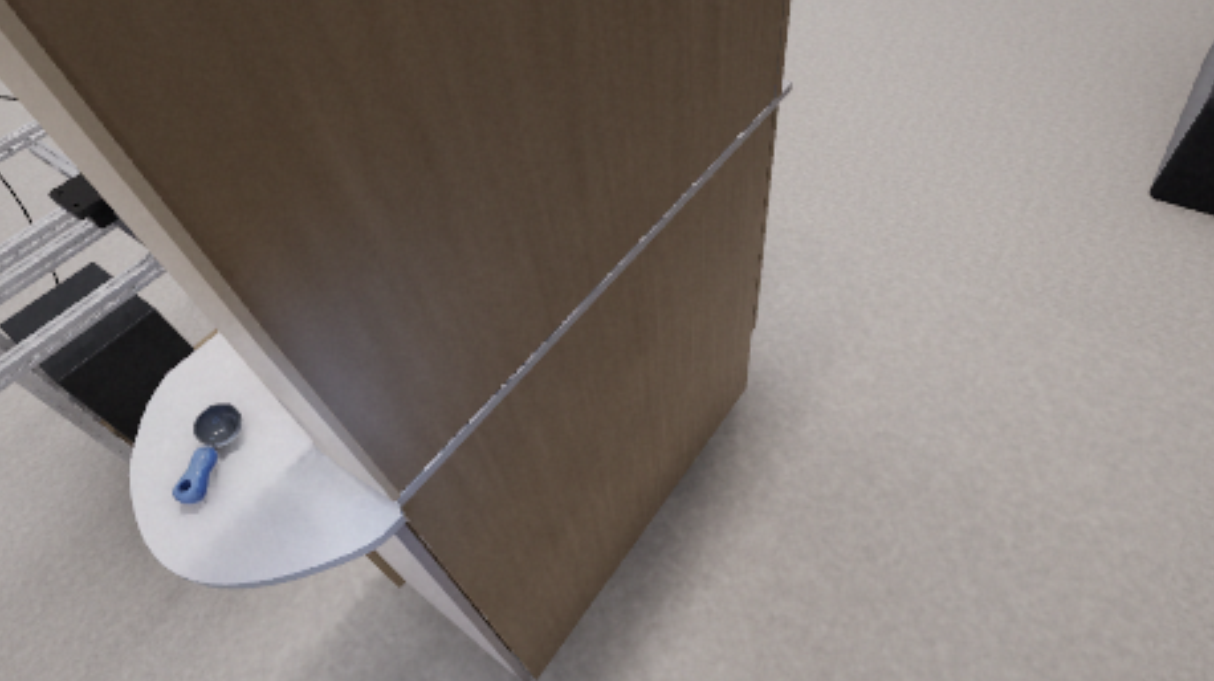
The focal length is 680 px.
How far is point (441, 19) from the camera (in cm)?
36.3
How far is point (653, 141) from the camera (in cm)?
59.5
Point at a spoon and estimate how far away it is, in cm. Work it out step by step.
Position in the image: (218, 425)
Opposite edges: (180, 500), (229, 402)
Span in the image = sqrt((229 - 180)^2 + (500 - 402)^2) = 110 px
True span: about 8.5 cm
Depth = focal length * true span / span in the image = 680 * 8.5 / 110 = 52.5 cm
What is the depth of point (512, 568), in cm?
73.4
